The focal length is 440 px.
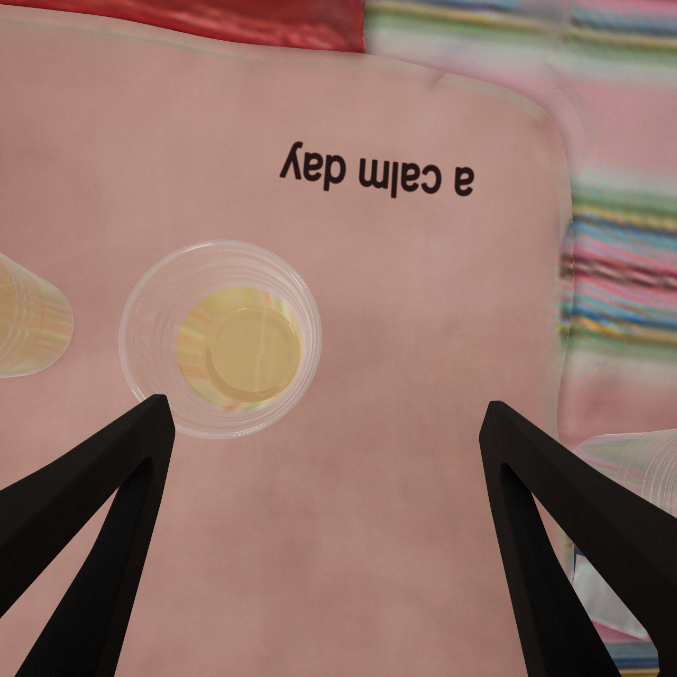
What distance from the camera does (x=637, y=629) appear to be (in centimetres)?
21.4

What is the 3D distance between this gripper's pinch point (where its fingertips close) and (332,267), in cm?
12.9

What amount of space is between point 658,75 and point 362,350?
0.23m

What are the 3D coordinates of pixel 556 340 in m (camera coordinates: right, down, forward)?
(0.114, 0.001, 0.232)

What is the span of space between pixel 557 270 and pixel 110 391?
235 millimetres

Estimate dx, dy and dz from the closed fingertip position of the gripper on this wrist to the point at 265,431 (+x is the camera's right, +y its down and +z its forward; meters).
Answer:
(-0.033, 0.026, 0.101)

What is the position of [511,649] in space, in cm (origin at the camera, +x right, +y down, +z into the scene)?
(8.2, 14.8, 21.0)

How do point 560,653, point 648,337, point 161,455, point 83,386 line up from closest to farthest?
point 560,653, point 161,455, point 83,386, point 648,337

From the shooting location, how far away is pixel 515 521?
0.10 m

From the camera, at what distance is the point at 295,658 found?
0.21m

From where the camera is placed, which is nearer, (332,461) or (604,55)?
(332,461)

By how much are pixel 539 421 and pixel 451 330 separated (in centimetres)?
6.4

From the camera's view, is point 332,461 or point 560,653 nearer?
point 560,653

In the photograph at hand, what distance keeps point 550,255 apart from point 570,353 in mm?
53

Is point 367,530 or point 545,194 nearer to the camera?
point 367,530

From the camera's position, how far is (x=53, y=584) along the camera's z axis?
0.20 metres

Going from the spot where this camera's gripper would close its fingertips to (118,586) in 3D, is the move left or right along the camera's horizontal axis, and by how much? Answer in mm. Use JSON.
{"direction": "left", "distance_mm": 41}

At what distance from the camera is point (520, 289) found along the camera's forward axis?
234 millimetres

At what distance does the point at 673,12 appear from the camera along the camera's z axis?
255mm

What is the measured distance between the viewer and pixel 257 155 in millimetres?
235

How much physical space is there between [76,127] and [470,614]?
0.31 meters

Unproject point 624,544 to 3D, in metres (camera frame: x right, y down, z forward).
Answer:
(0.040, 0.029, 0.062)

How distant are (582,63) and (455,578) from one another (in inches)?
10.99

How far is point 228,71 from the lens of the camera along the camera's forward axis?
0.24 metres

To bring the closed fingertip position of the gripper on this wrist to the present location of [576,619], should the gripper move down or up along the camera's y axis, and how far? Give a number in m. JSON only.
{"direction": "down", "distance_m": 0.036}

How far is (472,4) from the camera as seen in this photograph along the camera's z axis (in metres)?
0.25

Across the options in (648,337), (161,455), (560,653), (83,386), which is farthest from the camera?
(648,337)
